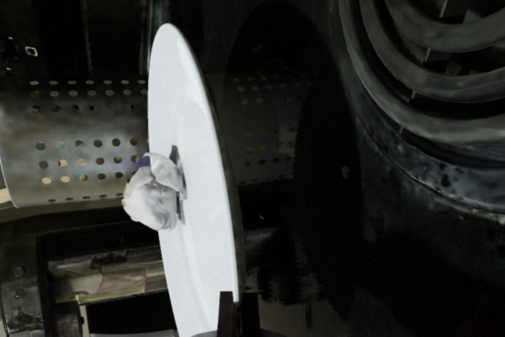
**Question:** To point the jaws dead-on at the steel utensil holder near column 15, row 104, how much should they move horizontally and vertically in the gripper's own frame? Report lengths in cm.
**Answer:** 18.3cm left; 6.2cm up

